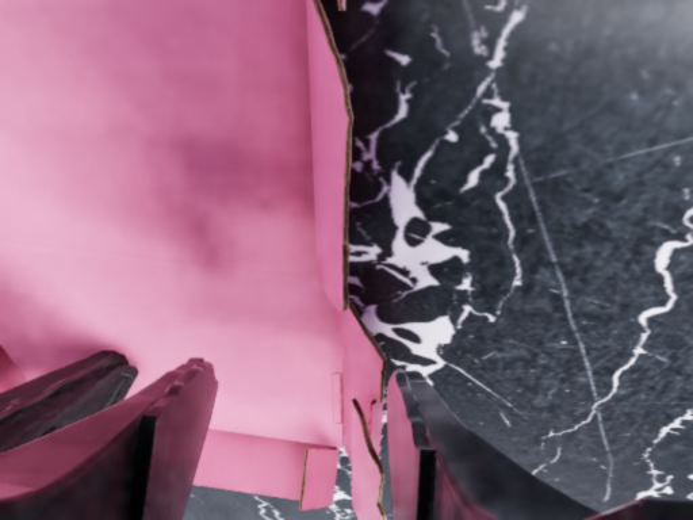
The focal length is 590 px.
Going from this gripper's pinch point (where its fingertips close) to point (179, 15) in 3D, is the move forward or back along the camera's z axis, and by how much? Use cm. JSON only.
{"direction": "back", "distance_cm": 2.8}

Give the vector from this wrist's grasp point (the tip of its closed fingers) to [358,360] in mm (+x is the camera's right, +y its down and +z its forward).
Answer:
(13, 6, 25)

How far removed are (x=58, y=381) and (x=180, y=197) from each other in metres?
0.084

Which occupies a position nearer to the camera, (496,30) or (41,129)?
(496,30)

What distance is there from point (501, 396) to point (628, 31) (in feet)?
0.408

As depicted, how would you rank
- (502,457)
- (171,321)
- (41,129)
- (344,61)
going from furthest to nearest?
(171,321), (41,129), (344,61), (502,457)

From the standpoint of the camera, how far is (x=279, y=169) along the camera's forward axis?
0.137 m

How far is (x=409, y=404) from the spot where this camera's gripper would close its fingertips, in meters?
0.033

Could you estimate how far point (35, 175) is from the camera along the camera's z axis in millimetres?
150

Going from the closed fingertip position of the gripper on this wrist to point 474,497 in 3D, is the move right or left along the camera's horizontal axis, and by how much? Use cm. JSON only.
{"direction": "right", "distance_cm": 2.6}

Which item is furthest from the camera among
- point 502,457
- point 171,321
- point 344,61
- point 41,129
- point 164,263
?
point 171,321

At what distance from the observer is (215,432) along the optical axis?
0.791 ft

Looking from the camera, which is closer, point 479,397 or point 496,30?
point 496,30

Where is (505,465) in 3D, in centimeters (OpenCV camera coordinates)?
(2.4, 3.1, 9.1)

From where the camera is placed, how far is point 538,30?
107mm

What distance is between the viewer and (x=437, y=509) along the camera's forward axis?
9.4 centimetres

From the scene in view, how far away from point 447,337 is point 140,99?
0.106 meters

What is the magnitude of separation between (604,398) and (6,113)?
0.185m

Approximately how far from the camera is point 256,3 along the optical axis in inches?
4.28

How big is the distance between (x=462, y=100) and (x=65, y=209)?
0.107 meters

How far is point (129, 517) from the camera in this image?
102mm

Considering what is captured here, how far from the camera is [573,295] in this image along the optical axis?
0.511 feet

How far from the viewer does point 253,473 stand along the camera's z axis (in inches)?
9.28

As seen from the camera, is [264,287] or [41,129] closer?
[41,129]

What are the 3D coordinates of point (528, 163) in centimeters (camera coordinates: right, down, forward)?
(3.9, -2.1, 12.8)

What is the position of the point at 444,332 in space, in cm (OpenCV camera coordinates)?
(2.9, 2.1, 17.5)

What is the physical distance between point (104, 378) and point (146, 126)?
10.0 cm
